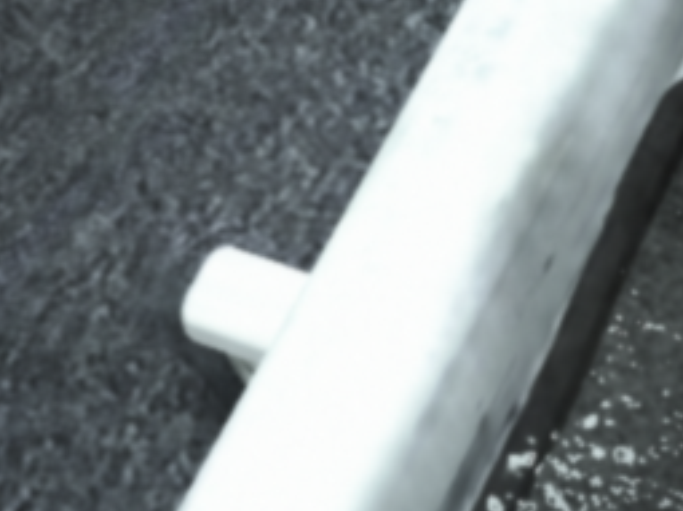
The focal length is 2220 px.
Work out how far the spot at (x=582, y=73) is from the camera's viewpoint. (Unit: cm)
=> 33.1cm
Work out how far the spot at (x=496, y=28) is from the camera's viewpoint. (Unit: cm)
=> 33.0cm
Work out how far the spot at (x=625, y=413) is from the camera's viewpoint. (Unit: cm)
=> 28.3cm
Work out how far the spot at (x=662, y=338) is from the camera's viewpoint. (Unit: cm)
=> 28.9cm
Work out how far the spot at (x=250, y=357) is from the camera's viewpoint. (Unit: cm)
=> 115.1cm
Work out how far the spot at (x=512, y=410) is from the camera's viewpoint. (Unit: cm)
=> 32.1cm
